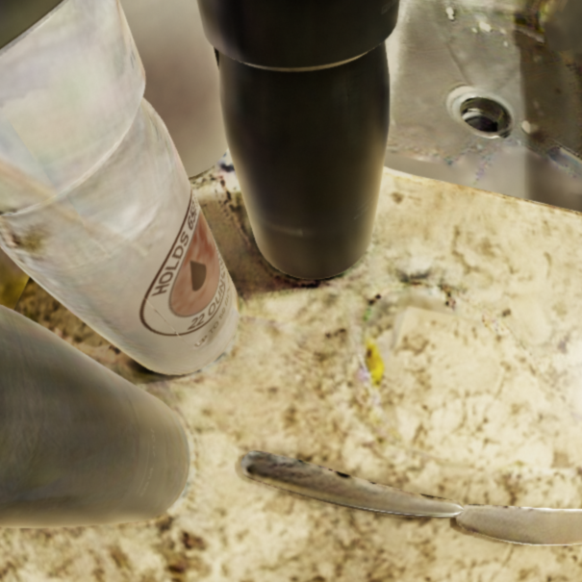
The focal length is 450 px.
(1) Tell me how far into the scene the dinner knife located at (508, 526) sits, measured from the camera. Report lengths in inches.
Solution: It's about 7.5 inches away.
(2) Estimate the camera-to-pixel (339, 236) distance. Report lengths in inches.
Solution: 8.6 inches from the camera.
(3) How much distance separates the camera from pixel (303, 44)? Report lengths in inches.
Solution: 4.6 inches.
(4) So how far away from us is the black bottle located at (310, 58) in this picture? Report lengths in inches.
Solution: I'd estimate 4.8 inches.
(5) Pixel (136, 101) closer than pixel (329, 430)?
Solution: yes
